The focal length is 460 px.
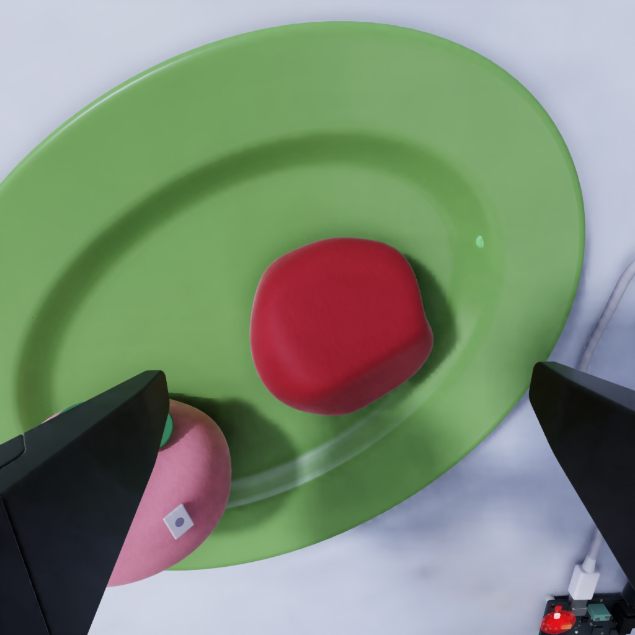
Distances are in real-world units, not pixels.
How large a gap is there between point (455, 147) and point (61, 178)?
0.110 metres

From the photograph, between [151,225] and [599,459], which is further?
[151,225]

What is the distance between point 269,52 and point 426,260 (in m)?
0.078

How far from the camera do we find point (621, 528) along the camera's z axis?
8.3 centimetres

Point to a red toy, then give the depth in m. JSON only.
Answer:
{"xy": [333, 327], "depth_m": 0.119}

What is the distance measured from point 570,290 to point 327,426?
9.7cm

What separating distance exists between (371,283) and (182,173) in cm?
6.2

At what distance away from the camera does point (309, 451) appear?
0.597ft

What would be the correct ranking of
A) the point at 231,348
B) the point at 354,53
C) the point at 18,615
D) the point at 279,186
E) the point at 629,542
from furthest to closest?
the point at 231,348, the point at 279,186, the point at 354,53, the point at 629,542, the point at 18,615

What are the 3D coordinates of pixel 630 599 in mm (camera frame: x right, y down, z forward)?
(150, 135, 223)

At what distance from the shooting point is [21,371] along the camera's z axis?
0.157 metres

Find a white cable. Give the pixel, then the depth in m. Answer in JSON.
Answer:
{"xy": [583, 592], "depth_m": 0.222}

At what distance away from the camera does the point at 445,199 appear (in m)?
0.144

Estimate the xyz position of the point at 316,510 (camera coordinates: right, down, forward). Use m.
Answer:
(0.000, 0.075, 0.182)

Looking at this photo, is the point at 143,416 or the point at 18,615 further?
the point at 143,416

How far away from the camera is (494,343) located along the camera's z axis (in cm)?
15.6

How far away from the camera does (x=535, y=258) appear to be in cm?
14.4

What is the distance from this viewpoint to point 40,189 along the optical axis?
0.129 m

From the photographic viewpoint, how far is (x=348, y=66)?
0.120 meters
